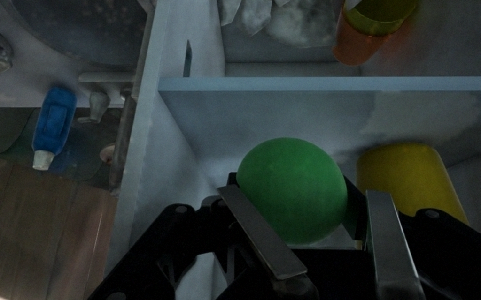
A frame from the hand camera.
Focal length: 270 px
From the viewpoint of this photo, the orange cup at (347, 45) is 36 cm away.
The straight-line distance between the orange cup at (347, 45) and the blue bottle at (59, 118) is 42 cm.
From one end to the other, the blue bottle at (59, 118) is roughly 10 cm.
